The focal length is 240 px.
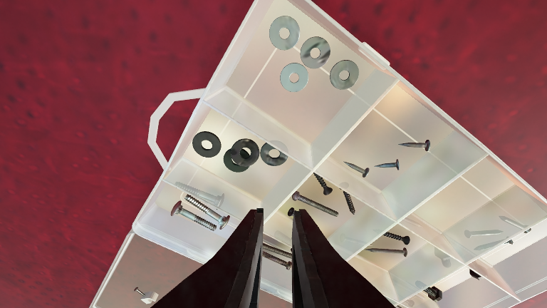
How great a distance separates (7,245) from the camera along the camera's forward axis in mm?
197

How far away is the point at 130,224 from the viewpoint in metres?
0.18

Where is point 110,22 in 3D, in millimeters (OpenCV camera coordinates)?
(-77, -62, 115)

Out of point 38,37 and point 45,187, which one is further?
point 45,187

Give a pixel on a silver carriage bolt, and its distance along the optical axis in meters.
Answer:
(178, 208), 0.154 meters

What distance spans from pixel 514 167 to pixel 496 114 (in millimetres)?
41

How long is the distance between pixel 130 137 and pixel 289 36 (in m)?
0.11

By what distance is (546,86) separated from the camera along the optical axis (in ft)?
0.40

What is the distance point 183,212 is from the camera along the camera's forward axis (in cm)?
15.9

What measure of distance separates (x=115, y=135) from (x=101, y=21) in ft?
0.20

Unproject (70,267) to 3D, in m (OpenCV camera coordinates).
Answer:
(-0.175, 0.098, 0.208)

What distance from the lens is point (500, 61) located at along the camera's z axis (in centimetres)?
11.6

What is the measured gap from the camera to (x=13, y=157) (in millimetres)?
154

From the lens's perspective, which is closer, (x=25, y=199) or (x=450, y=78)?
(x=450, y=78)

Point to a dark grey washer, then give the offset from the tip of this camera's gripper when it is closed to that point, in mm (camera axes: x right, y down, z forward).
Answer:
[234,155], offset (-24, -27, 39)

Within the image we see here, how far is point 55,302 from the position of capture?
0.776ft

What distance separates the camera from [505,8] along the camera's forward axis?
4.16 inches

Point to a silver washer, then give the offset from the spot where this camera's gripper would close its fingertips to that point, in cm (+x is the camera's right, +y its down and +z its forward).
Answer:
[320,43], offset (2.0, -7.8, 1.3)

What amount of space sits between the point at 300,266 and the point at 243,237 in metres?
0.02

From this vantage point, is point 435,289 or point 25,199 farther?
point 435,289
